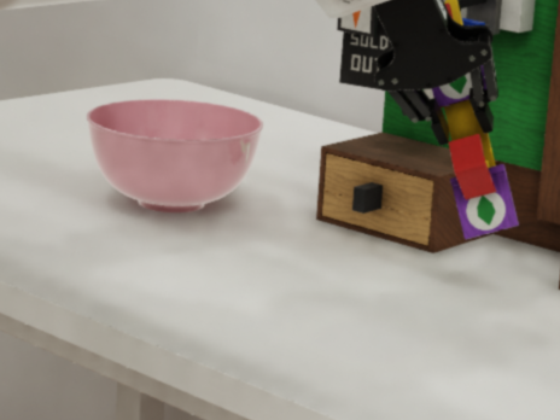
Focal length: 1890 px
The yellow bar seen at 476,171 to the point at 424,261, how far in feet?

0.4 feet

What distance is there between the purple rectangular card seen at 476,216 and the pink bowl seen at 157,165 in feet?

0.9 feet

At what distance from the camera does the purple rectangular card seen at 476,216 appear in feet?

4.6 feet

The yellow bar seen at 476,171 — depth in feet?

4.6 feet

Camera distance of the point at 60,310 in feet?

4.4 feet

Distance of the pink bowl seen at 157,165 from the lens in feet?

5.0 feet

